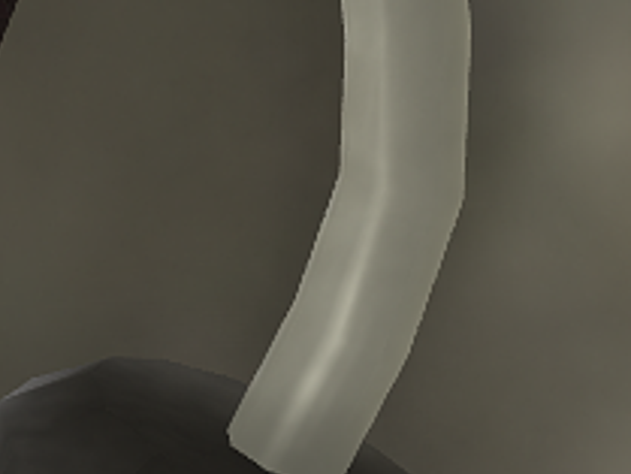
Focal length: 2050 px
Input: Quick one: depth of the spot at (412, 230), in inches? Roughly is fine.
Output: Around 5 inches.
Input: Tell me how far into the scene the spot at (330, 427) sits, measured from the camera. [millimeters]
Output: Around 130 millimeters.
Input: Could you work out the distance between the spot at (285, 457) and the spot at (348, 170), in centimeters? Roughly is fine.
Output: Around 2 centimeters.
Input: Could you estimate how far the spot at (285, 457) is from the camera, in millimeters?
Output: Around 131 millimeters.
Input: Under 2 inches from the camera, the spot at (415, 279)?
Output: No.
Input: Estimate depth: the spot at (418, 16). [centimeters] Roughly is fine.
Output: Around 13 centimeters.
